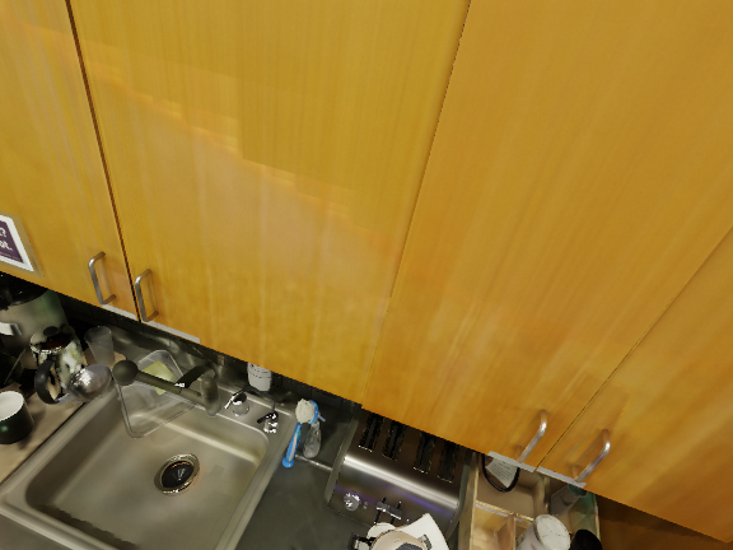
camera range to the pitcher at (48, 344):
102 cm
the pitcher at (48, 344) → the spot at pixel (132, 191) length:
66 cm
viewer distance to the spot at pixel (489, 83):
40 cm
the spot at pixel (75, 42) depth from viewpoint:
51 cm
